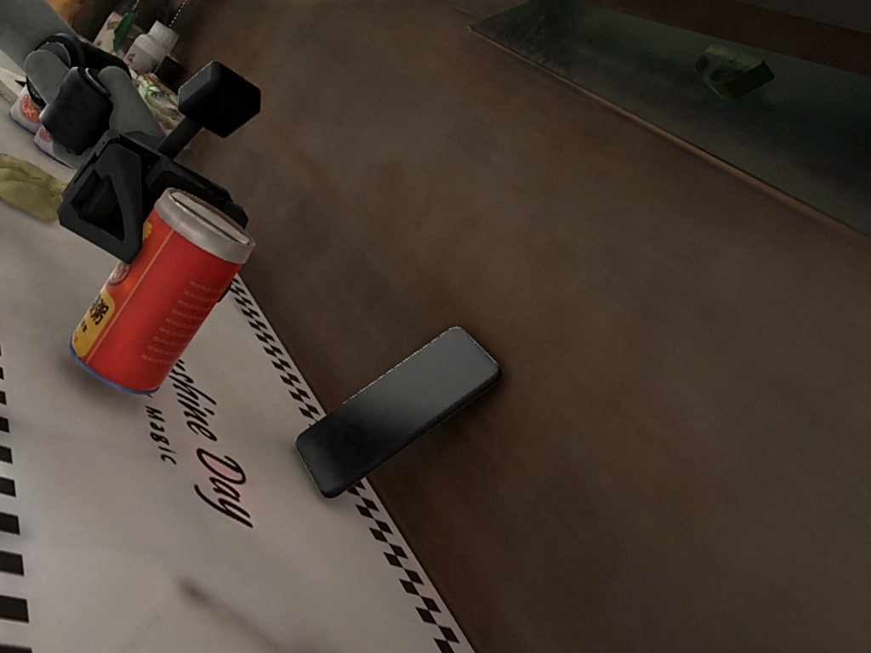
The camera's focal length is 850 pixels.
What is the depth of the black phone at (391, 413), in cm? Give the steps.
True size ≈ 16.3 cm
Opposite edges: (308, 472), (483, 349)
Size in pixels = √((483 - 308)² + (472 - 349)²) = 214 px
Distance = focal length · true size / size in pixels = 850 · 16.3 / 214 = 64.7 cm
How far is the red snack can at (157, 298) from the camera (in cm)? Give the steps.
True size ≈ 10.6 cm
Opposite edges: (104, 382), (193, 243)
Size in pixels = √((193 - 104)² + (382 - 243)²) = 165 px
Distance = focal length · true size / size in pixels = 850 · 10.6 / 165 = 54.6 cm
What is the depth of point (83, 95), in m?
0.622
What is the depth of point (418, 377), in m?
0.665
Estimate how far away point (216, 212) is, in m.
0.570
